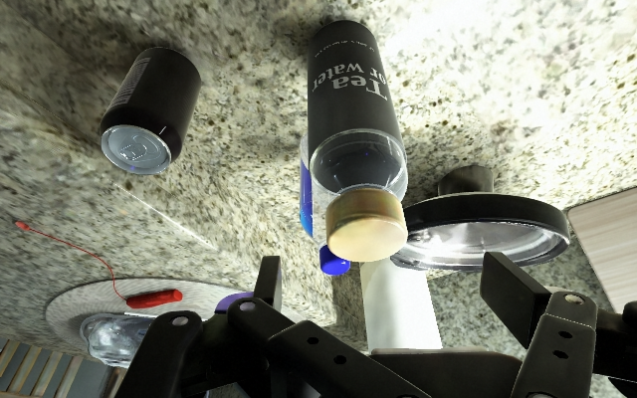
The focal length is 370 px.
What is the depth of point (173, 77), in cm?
33.3
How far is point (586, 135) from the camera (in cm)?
46.6
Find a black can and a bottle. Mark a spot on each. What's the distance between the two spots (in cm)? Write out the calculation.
Black can: pixel (133, 135), depth ≈ 29.6 cm
Bottle: pixel (338, 64), depth ≈ 29.4 cm
Offset in the image plane ≈ 17.5 cm
Depth offset = 29.6 - 29.4 = 0.2 cm
Straight-line distance = √(offset in the image plane² + depth offset²) = √(17.5² + 0.2²) = 17.5 cm
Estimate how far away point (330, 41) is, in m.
0.322
